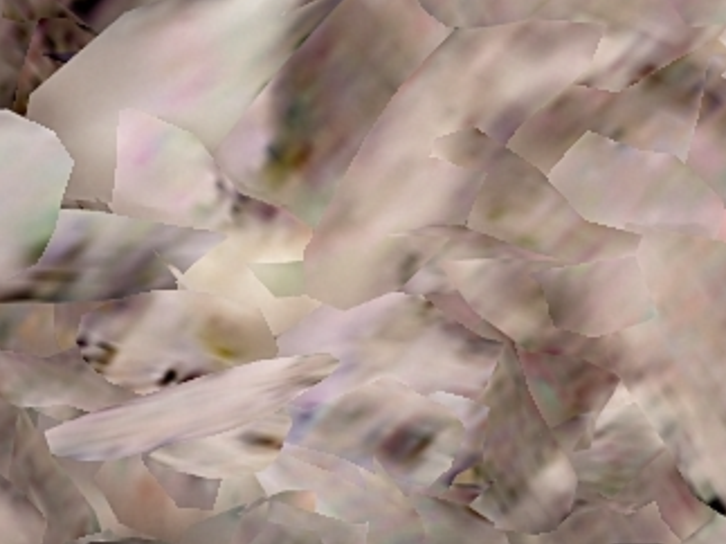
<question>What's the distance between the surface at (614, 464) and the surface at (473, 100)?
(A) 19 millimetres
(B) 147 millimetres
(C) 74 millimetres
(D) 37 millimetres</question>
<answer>D</answer>
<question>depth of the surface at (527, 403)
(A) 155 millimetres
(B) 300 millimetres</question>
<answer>A</answer>
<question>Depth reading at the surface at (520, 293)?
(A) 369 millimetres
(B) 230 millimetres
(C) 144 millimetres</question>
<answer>C</answer>
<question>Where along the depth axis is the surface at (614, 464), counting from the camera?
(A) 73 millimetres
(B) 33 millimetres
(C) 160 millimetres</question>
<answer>C</answer>
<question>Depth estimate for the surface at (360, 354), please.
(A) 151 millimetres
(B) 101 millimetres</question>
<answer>A</answer>
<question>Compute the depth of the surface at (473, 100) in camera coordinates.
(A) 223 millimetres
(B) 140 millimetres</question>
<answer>B</answer>
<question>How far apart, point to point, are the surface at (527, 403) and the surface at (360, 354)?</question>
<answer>15 millimetres</answer>
